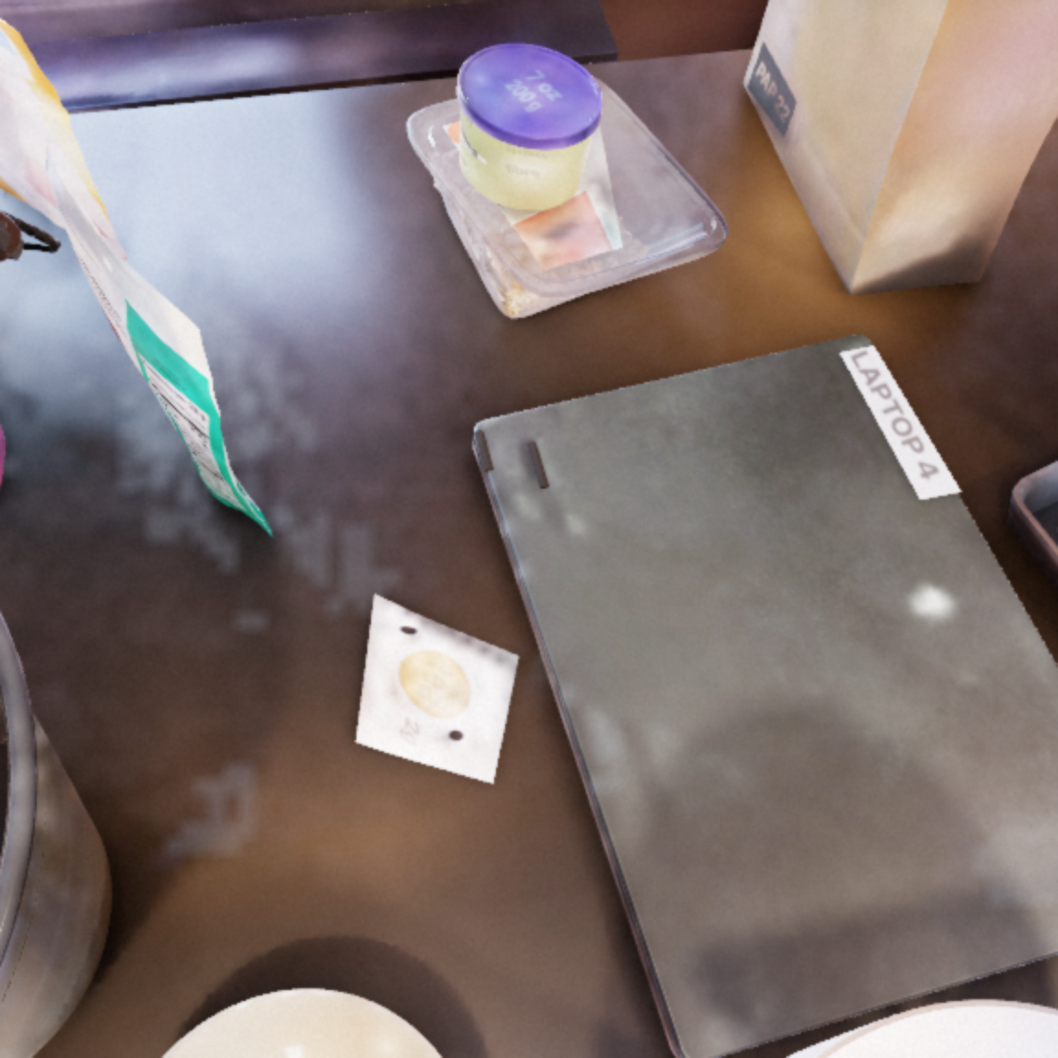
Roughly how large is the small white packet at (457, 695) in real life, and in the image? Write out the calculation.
Physical size ≈ 8.7 cm
Edges: (365, 669), (508, 710)
Apparent size = sqrt((508 - 365)^2 + (710 - 669)^2) = 149 px
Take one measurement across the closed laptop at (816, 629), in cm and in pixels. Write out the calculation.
Physical size ≈ 38.8 cm
Edges: (729, 364), (936, 991)
Apparent size = sqrt((936 - 729)^2 + (991 - 364)^2) = 660 px
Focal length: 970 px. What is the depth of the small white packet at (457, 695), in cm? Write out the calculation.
Depth = focal length * physical size / apparent size = 970 * 8.7 / 149 = 56.6 cm
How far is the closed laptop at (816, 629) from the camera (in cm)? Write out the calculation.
Depth = focal length * physical size / apparent size = 970 * 38.8 / 660 = 57.0 cm
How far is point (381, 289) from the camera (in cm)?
69.1
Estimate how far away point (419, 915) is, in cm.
52.1
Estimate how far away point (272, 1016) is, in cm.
45.4
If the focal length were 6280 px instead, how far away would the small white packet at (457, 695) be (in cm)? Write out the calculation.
Depth = focal length * physical size / apparent size = 6280 * 8.7 / 149 = 366.7 cm
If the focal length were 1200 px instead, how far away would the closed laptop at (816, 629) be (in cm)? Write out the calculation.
Depth = focal length * physical size / apparent size = 1200 * 38.8 / 660 = 70.5 cm
